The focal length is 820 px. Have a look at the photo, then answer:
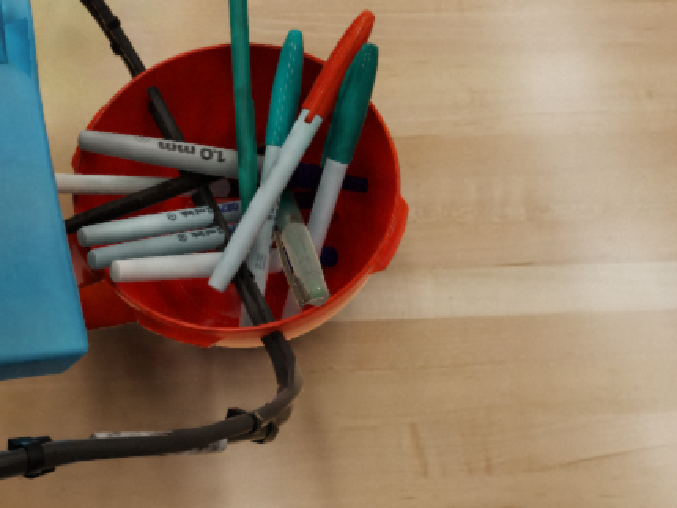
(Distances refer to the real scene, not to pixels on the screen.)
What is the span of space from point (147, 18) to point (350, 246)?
0.602ft

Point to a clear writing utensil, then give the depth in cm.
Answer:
(288, 225), 36.0 cm

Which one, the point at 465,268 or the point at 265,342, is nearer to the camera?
the point at 265,342

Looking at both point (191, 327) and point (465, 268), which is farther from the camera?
point (465, 268)

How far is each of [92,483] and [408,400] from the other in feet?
0.503

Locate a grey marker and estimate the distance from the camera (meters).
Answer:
(115, 145), 0.352 meters

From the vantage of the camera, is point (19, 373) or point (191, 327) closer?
point (19, 373)

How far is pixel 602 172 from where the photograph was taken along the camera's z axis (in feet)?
1.463

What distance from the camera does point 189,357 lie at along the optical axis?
406mm

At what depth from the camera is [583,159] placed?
1.472 feet

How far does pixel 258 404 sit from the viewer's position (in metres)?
0.398

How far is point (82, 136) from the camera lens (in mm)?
348

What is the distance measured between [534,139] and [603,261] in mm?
78

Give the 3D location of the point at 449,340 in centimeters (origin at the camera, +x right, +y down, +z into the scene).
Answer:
(5.6, 4.3, 41.1)

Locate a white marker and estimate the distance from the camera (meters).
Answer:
(166,263), 0.343 meters

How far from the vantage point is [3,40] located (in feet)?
0.808

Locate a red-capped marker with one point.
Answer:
[257,208]

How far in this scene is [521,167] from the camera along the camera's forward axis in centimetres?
44.6

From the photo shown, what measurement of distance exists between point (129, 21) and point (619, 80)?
281 mm

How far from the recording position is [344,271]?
0.417m

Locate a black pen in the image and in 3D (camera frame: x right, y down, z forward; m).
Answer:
(106,209), at (-0.095, -0.018, 0.341)

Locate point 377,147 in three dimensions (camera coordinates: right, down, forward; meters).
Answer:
(0.018, -0.049, 0.379)
